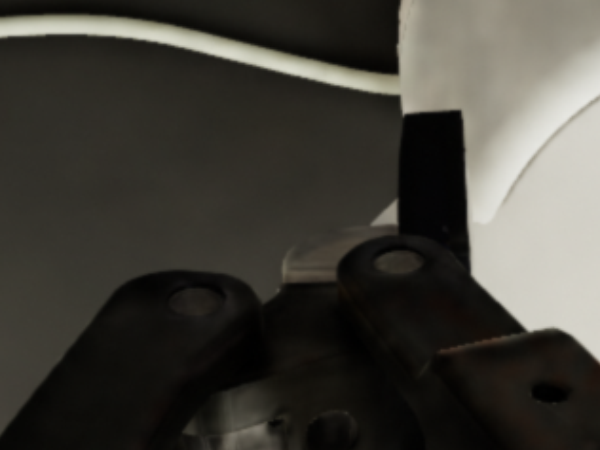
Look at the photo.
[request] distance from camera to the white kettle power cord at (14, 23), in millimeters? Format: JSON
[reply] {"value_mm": 414}
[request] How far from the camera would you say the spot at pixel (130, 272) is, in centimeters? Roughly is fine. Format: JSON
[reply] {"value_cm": 45}
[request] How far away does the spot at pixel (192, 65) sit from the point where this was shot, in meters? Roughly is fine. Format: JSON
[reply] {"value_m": 0.42}
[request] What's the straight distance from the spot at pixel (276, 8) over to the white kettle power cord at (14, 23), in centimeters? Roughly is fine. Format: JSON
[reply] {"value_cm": 8}
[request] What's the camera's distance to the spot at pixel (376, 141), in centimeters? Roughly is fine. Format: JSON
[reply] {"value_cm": 43}
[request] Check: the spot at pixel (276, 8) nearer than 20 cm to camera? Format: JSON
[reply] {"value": false}
